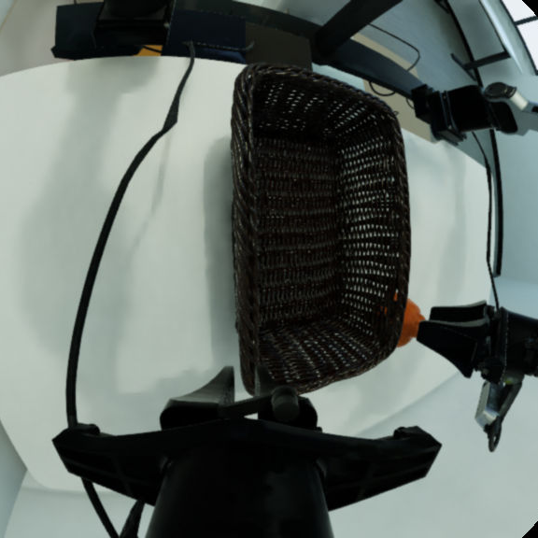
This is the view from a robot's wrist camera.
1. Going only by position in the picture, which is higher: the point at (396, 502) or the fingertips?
the fingertips
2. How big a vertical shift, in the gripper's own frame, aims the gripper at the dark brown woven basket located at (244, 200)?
11.8 cm up
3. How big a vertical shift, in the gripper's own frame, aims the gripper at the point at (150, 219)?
11.2 cm up
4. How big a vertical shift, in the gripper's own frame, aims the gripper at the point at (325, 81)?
23.8 cm up
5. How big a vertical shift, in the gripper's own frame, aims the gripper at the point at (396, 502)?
29.9 cm down
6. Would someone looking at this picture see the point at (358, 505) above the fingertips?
no
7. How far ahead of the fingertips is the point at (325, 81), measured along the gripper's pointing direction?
about 5.8 cm
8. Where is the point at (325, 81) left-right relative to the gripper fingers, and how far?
7.0 cm right
